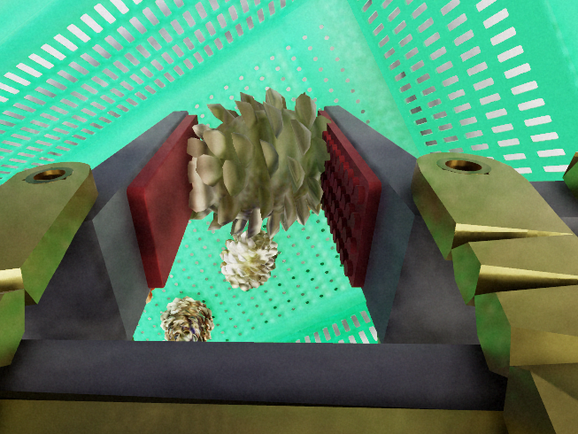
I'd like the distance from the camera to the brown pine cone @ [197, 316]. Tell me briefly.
Maybe 235 mm.
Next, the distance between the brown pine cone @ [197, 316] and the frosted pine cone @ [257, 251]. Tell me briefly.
About 68 mm apart.
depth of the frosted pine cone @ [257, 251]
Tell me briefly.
Somewhere near 220 mm.
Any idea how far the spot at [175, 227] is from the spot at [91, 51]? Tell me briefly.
Around 135 mm.
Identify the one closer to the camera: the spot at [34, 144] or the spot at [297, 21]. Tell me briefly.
The spot at [34, 144] is nearer the lens.
